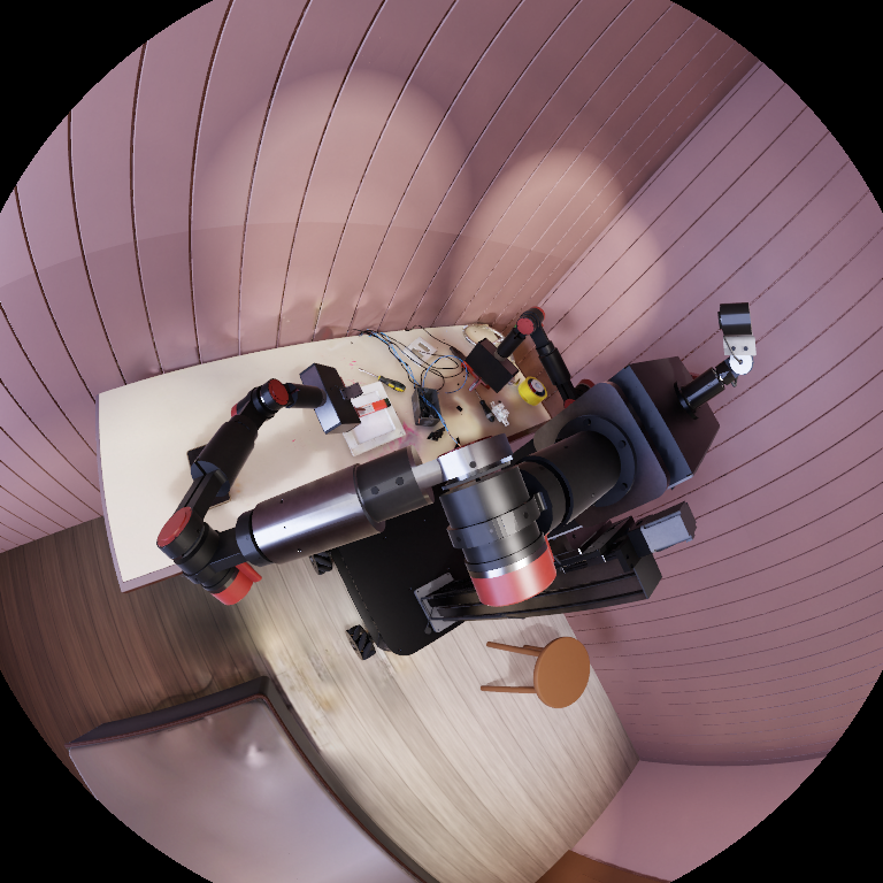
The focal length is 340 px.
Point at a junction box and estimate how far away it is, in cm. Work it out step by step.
Pixel: (430, 420)
Endpoints: (423, 387), (429, 426)
Apparent size = √((429 - 423)² + (426 - 387)²) = 39 px
Actual size ≈ 11.9 cm
Distance from the camera = focal length · actual size / apparent size = 340 · 11.9 / 39 = 103.7 cm
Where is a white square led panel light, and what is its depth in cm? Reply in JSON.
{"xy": [392, 429], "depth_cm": 92.3}
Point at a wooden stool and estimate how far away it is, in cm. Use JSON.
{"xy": [560, 688], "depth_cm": 110.2}
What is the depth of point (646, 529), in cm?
50.8
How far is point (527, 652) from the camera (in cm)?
128.3
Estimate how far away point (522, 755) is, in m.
1.256
